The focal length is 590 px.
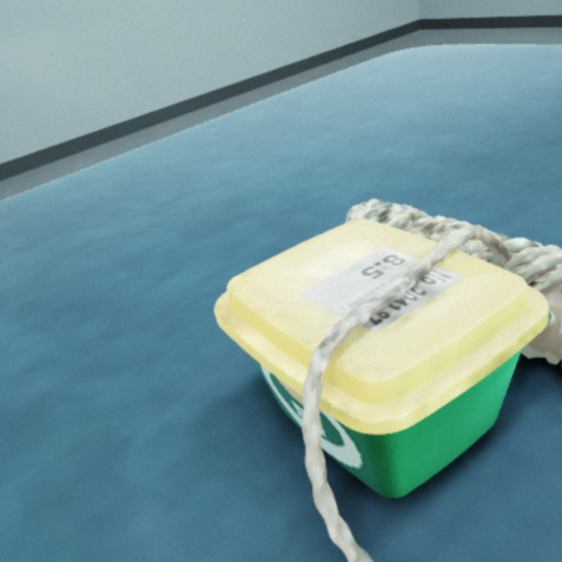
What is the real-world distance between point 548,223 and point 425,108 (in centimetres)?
25.0

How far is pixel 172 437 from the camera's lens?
0.21m

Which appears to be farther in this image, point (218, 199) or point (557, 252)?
point (218, 199)

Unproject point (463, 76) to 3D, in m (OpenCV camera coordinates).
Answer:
(0.184, -0.204, 0.586)

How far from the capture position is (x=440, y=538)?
15.5 centimetres

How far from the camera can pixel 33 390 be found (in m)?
0.26

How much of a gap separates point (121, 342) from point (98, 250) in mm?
119

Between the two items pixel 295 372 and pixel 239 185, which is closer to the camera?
pixel 295 372

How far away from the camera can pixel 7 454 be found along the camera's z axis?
0.23m

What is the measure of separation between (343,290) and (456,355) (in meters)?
0.04

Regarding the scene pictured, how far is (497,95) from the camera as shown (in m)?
0.51

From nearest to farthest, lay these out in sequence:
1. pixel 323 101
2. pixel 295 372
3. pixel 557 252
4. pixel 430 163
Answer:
1. pixel 295 372
2. pixel 557 252
3. pixel 430 163
4. pixel 323 101

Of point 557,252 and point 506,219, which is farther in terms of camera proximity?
point 506,219

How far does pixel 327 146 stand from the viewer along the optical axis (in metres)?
0.47

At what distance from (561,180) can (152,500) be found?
0.29 metres

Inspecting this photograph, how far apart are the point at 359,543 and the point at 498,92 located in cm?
46.5

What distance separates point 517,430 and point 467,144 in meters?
0.28

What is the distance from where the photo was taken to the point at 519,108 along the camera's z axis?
1.531 ft

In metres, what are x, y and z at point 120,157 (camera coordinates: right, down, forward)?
(-0.144, -0.111, 0.557)

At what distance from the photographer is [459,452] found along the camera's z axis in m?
0.17

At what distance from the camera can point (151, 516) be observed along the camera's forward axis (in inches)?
7.29

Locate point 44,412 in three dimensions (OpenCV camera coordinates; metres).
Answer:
(-0.095, 0.054, 0.244)

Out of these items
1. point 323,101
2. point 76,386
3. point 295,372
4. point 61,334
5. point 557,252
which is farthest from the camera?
point 323,101
